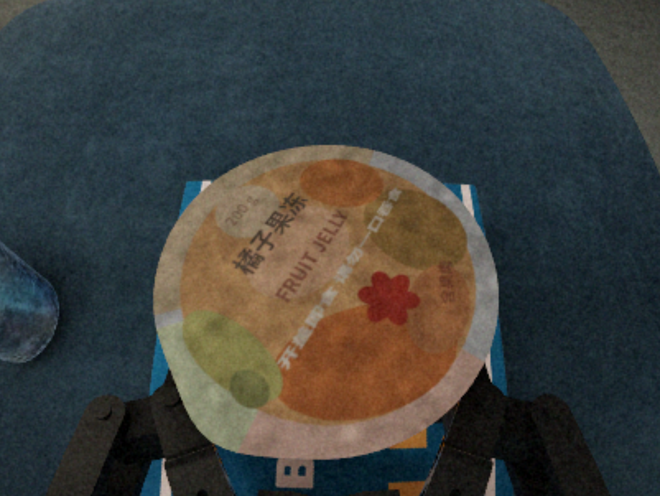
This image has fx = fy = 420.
how far away is the spot at (2, 267) from the orange cup @ (343, 322)
Answer:
17.0 centimetres.
Give an estimate of the distance between the spot at (71, 28) and the spot at (425, 460).
Answer:
50.1 centimetres.
Taking the spot at (425, 460) as the closer one, how much farther is the spot at (323, 114)?
Answer:
15.0 centimetres.
